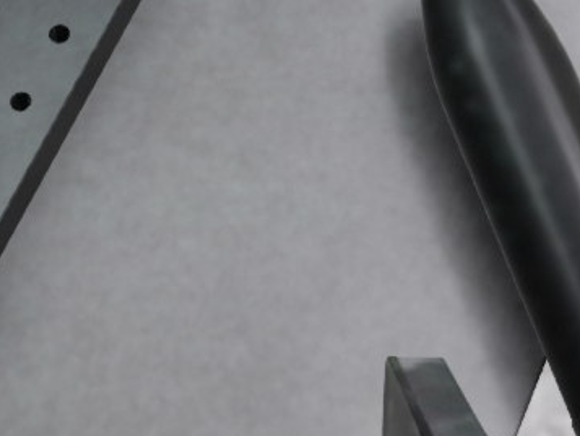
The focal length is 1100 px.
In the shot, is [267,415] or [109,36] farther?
[109,36]

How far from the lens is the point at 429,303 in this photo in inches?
13.09

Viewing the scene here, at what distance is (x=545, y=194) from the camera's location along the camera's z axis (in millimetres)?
305

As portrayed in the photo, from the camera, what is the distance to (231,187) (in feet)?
1.12

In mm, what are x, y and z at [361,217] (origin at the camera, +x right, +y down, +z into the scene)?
(22, 0, 340)

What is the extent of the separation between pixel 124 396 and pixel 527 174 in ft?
0.43

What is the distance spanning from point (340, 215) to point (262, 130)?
0.04 meters

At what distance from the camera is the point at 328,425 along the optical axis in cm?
32.0

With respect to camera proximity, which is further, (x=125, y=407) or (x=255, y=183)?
(x=255, y=183)

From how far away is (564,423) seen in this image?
129.0cm

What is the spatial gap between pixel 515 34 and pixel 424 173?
52 mm

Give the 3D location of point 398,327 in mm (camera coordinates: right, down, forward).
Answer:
(32, 32, 330)

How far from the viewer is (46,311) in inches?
12.87

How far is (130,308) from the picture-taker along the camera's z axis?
328mm

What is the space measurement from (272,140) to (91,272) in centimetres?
7.0

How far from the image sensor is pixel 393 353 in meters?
0.33

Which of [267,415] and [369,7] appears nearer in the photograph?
[267,415]
